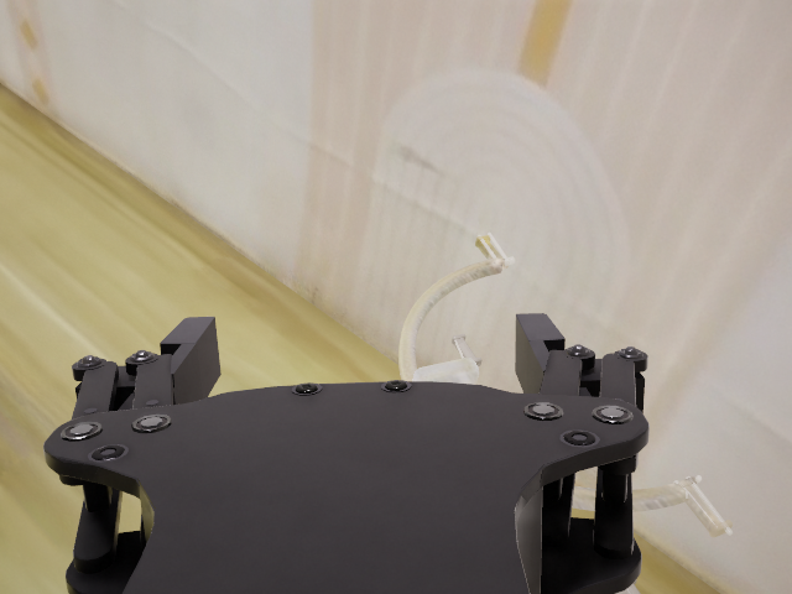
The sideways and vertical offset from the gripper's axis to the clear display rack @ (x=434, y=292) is 2.3 cm to the right and 2.1 cm down.
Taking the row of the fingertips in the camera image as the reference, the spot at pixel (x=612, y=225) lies above it.
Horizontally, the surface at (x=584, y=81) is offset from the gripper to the right.
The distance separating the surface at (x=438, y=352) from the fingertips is 31.7 cm.
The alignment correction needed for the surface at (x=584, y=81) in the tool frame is 9.0 cm to the right and 6.0 cm up.
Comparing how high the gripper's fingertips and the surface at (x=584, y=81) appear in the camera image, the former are lower.
